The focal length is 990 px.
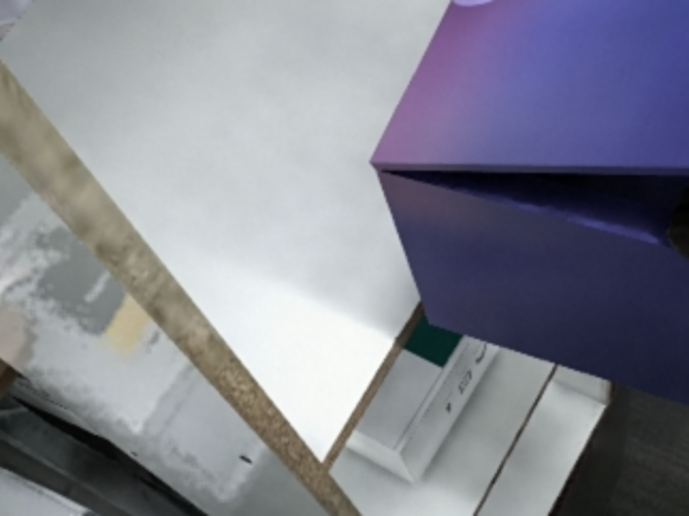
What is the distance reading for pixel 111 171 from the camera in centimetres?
50.8

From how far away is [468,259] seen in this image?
0.318 m

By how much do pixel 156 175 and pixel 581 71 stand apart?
281mm

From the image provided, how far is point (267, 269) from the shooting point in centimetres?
45.9

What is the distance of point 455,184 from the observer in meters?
0.286

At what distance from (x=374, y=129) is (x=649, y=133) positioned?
0.253m

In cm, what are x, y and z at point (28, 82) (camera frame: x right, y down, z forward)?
(-16.9, -9.3, 55.2)

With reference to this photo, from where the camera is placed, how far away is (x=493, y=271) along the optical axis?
318 millimetres

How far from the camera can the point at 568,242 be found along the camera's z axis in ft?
0.924

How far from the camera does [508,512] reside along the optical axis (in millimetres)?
969

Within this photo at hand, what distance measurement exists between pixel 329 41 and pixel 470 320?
0.700 feet

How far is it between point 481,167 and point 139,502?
142.7 centimetres

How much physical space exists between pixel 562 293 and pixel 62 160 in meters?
0.161

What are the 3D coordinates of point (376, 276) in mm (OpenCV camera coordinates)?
(15, 8, 444)

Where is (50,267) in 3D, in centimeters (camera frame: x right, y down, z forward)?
(-8.2, 0.3, 28.3)

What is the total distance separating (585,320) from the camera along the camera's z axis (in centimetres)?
31.9

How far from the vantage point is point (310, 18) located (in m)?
0.530
